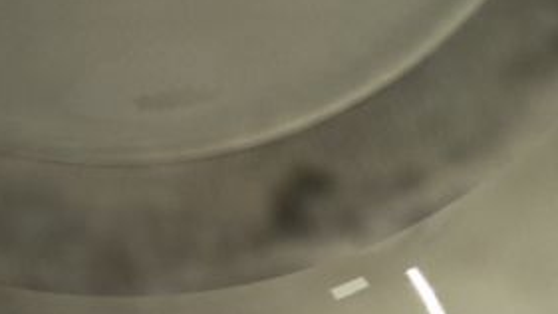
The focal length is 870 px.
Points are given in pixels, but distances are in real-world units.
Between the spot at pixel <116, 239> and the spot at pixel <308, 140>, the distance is 0.9 cm.
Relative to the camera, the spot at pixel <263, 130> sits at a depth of 3.8 cm.
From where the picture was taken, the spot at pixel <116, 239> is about 3.6 cm away.
